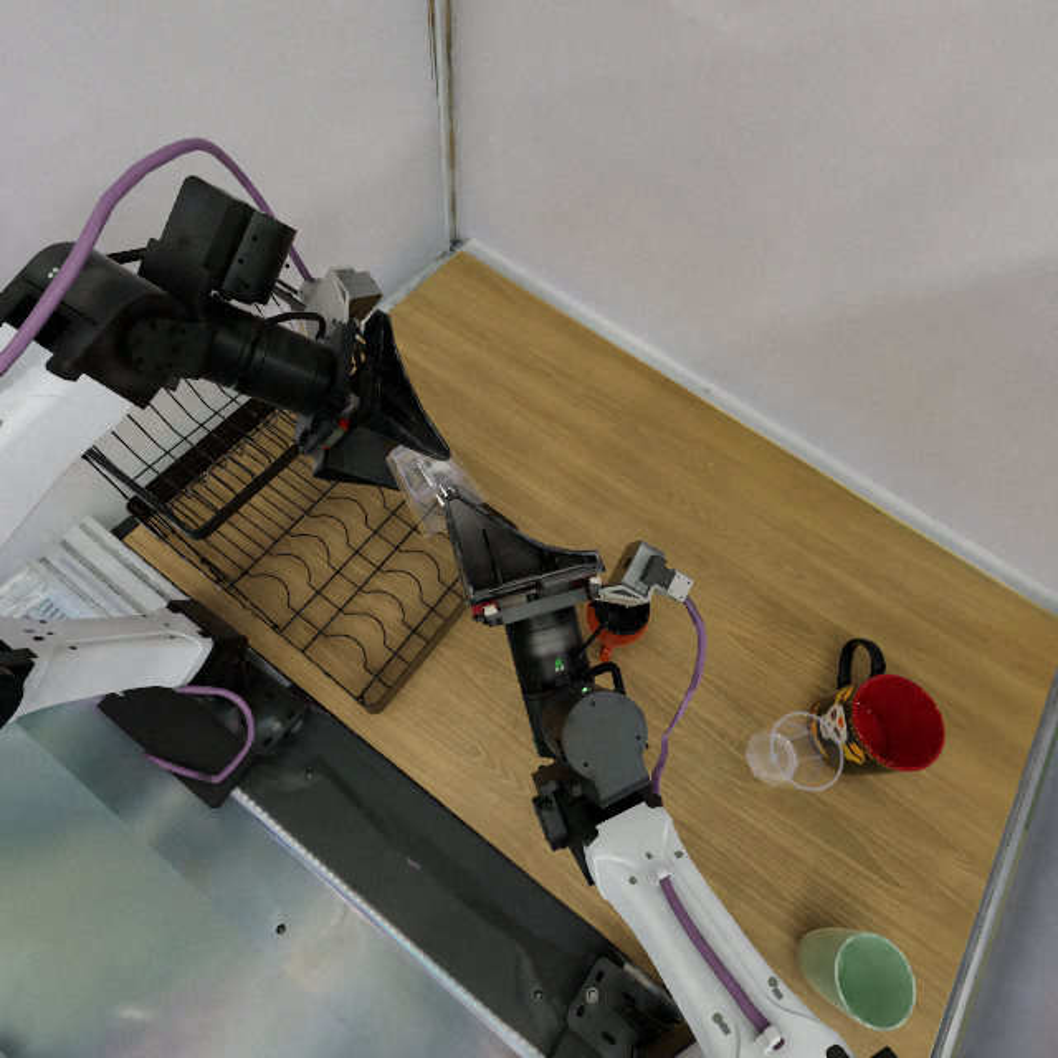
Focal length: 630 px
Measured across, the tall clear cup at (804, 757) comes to 10.7 centimeters.
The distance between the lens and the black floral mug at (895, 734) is 77.4 centimeters.
